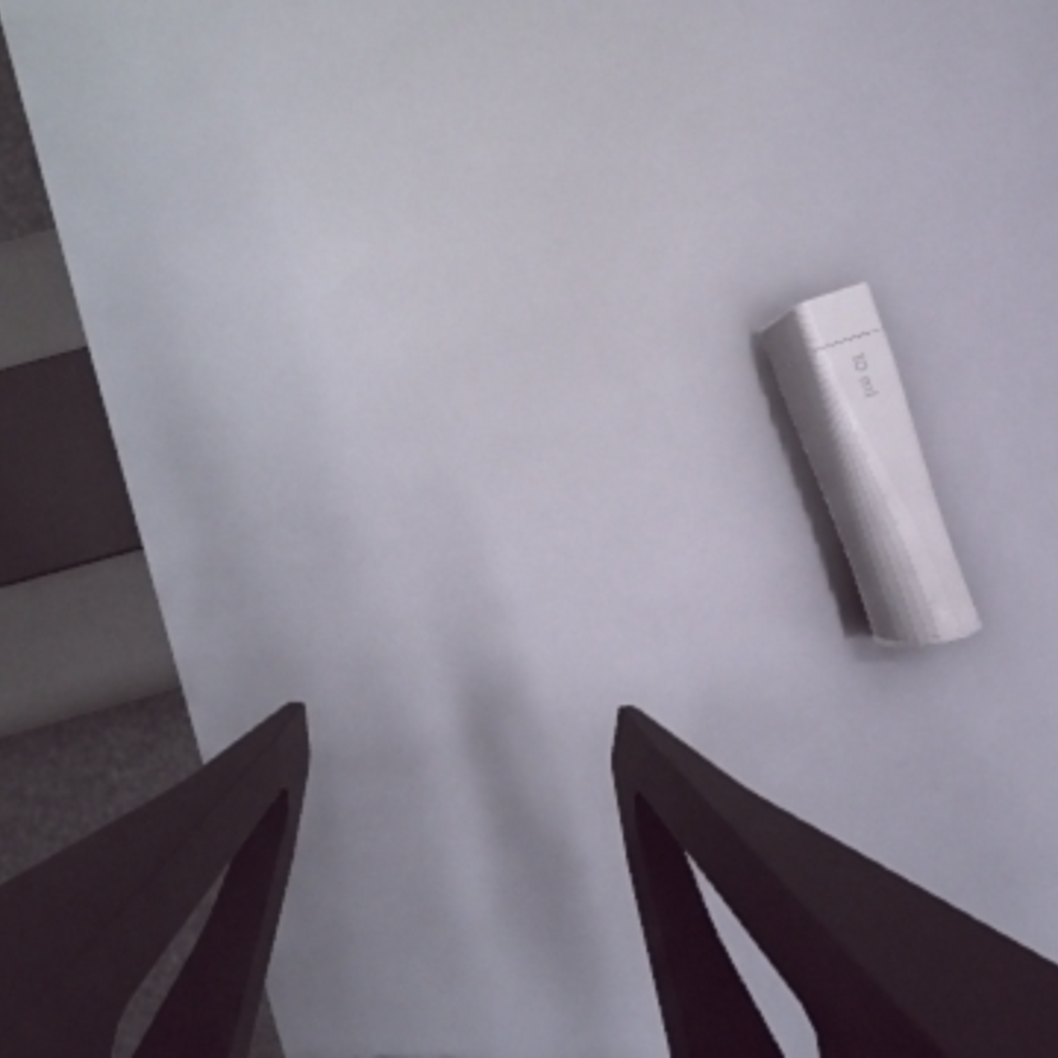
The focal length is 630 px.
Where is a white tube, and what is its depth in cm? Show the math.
Pixel: (886, 465)
Endpoints: (812, 300), (892, 540)
Size in the image = sqrt((892 - 812)**2 + (540 - 300)**2) = 253 px
Real size ~ 6.1 cm
Distance from the camera = focal length * real size / size in the image = 630 * 6.1 / 253 = 15.2 cm
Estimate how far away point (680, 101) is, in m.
0.172
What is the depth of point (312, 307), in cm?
16.9
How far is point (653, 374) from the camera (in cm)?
17.0
